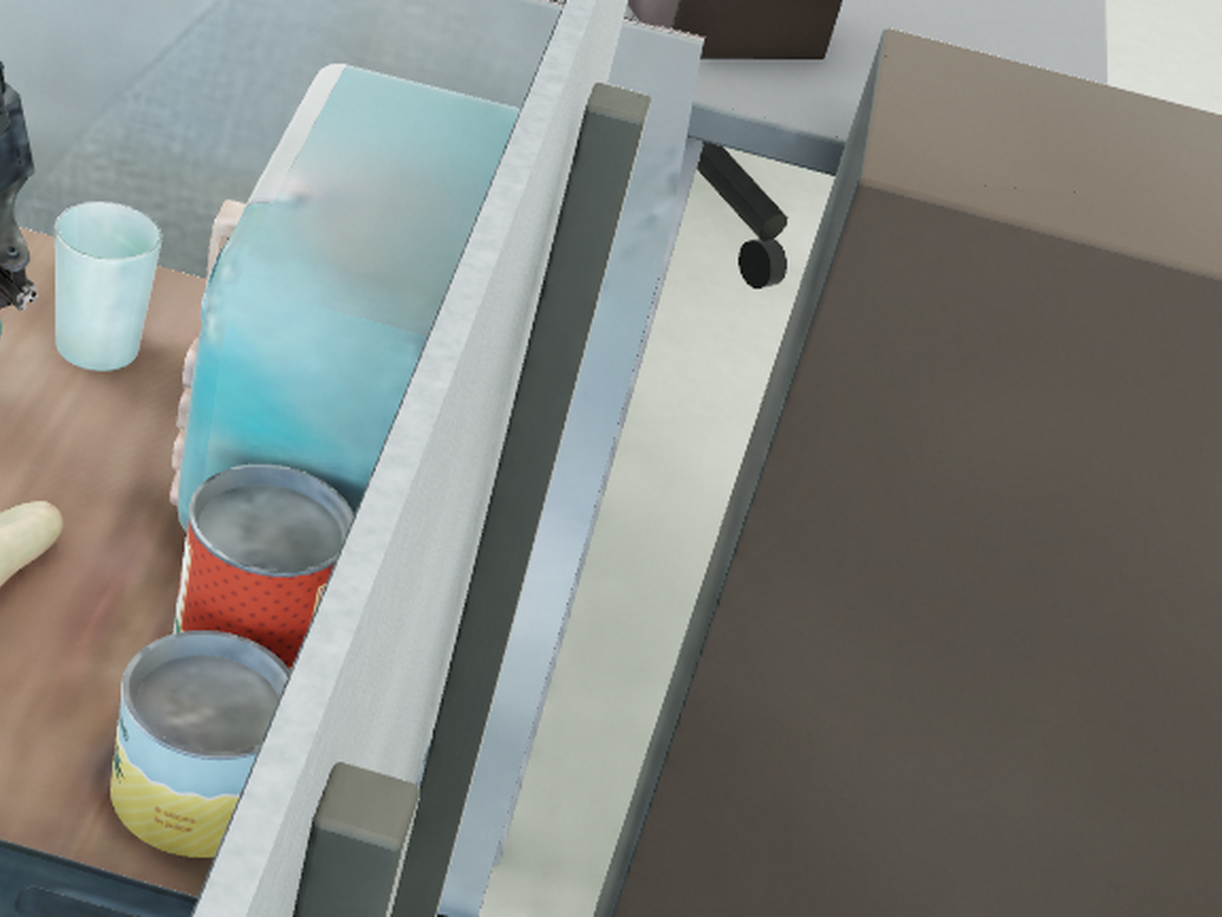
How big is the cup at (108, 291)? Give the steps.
Actual size ≈ 8.1 cm
Edge pixels: (108, 202), (108, 371)
Size in pixels = 371 − 202 = 169 px
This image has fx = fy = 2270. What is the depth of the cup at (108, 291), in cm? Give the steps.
Distance from the camera = focal length × actual size ÷ size in pixels = 2270 × 8.1 ÷ 169 = 108.8 cm
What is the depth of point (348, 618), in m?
0.507
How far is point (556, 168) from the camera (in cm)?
81.7
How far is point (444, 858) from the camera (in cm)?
105.7
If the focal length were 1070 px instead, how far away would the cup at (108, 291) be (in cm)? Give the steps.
Distance from the camera = focal length × actual size ÷ size in pixels = 1070 × 8.1 ÷ 169 = 51.3 cm
